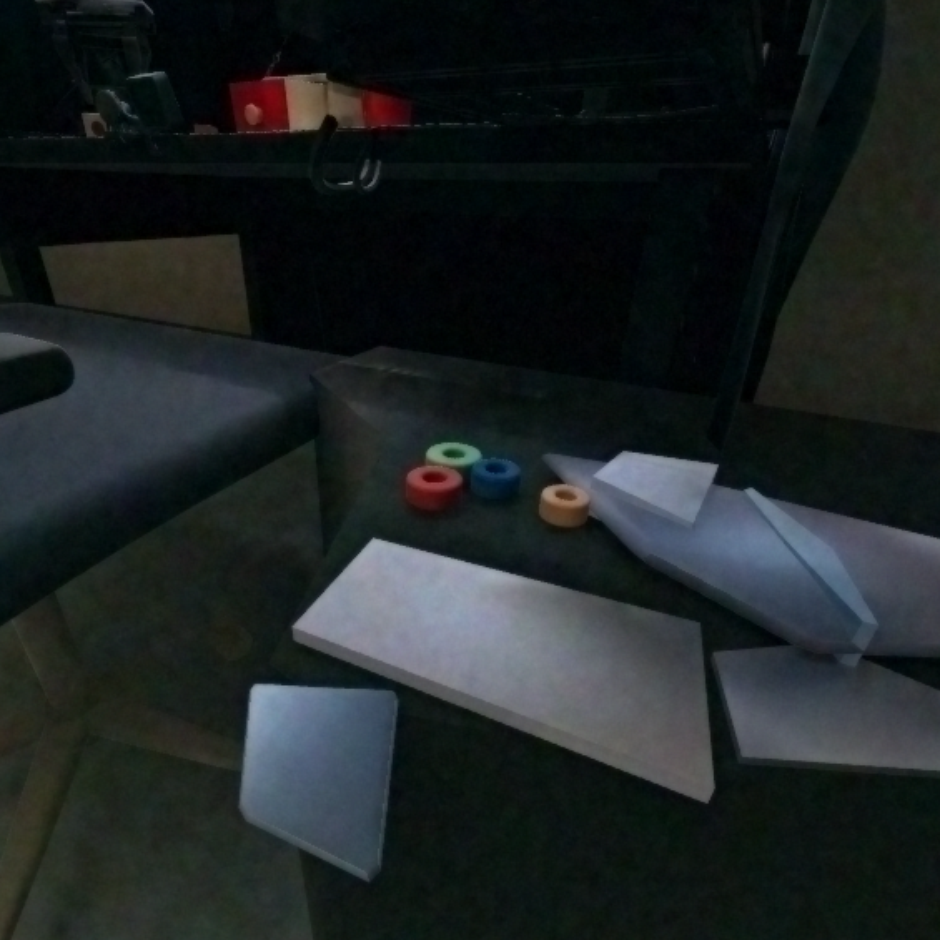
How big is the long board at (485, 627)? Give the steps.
Real size ≈ 16.1 cm
Opposite edges: (343, 571), (708, 715)
Size in pixels = sqrt((708 - 343)^2 + (715 - 571)^2) = 392 px
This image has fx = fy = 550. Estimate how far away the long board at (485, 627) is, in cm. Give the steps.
Depth = focal length * real size / size in pixels = 550 * 16.1 / 392 = 22.6 cm
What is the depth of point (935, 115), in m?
1.339
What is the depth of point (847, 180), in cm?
146.0
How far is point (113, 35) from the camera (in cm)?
97.6
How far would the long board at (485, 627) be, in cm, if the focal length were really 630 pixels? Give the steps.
Depth = focal length * real size / size in pixels = 630 * 16.1 / 392 = 25.9 cm
